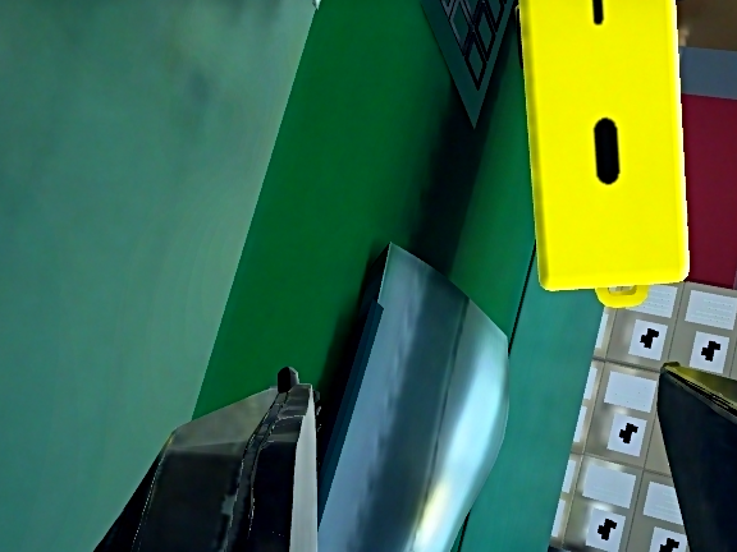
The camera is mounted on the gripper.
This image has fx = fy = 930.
[request] What's the depth to the surface at 399,281 (cm)?
[reply] roughly 46.1 centimeters
[request] What's the depth to the surface at 429,428 (cm)?
[reply] roughly 53.3 centimeters
[request] What's the depth to the surface at 8,107 (cm)?
[reply] roughly 23.3 centimeters
[request] What's the depth to the surface at 532,387 (cm)?
[reply] roughly 82.4 centimeters
[request] What's the depth to the surface at 727,516 (cm)?
[reply] roughly 8.0 centimeters
